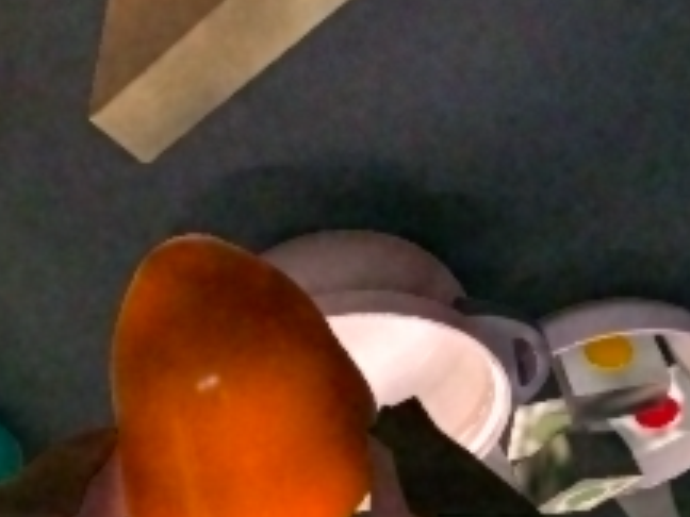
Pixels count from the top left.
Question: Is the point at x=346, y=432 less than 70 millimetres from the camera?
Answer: no

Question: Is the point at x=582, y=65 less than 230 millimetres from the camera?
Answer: no

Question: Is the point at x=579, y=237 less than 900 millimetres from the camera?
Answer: yes

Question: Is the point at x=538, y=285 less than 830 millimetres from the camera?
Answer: yes

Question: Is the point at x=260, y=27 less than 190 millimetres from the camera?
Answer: yes

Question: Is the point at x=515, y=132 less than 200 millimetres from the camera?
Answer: no

